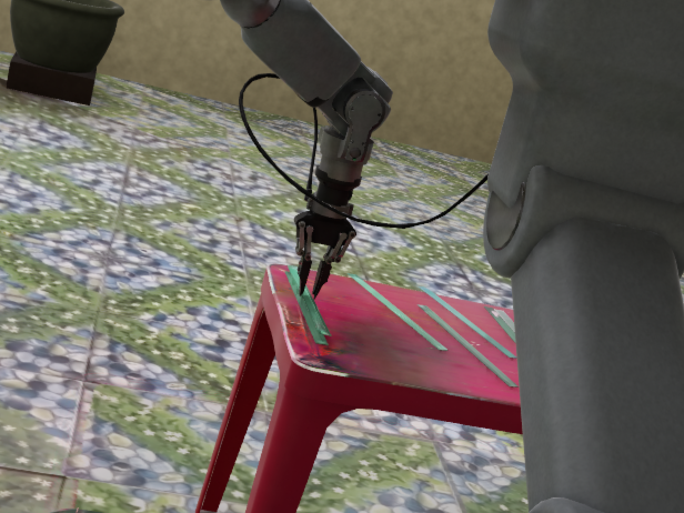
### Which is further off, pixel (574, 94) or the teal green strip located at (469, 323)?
the teal green strip located at (469, 323)

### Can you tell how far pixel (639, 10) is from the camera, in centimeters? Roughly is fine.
111 cm

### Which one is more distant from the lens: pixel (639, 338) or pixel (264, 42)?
pixel (264, 42)

